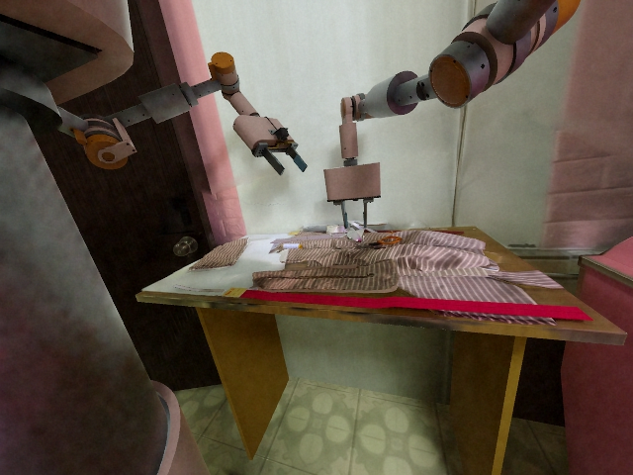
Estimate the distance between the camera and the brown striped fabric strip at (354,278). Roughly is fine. 0.44 m.
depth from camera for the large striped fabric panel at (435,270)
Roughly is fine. 0.40 m.
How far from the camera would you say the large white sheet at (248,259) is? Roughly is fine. 0.62 m.
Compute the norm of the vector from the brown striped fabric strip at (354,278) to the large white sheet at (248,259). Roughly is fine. 0.32 m.
